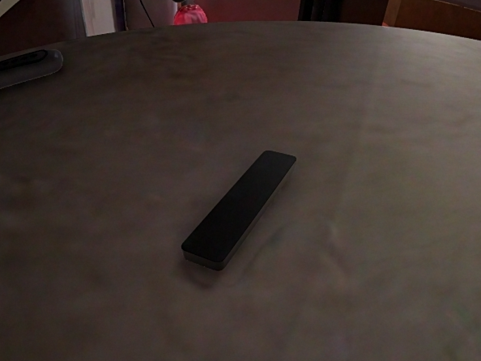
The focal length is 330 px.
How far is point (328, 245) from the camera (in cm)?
7.8
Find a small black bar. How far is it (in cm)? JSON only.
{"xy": [221, 247], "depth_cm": 7.0}
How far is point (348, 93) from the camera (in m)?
0.13
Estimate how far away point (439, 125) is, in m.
0.12
